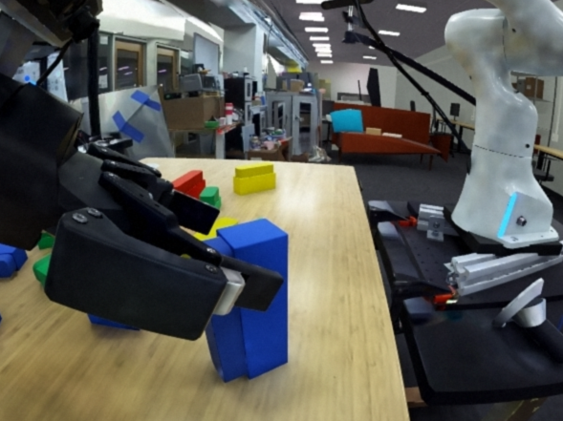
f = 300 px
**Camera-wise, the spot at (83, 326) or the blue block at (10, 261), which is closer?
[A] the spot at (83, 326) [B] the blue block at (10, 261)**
A

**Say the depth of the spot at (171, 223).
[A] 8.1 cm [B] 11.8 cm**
B

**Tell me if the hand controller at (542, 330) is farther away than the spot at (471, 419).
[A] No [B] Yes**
A

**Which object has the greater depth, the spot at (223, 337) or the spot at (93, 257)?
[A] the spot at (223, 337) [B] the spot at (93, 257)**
A

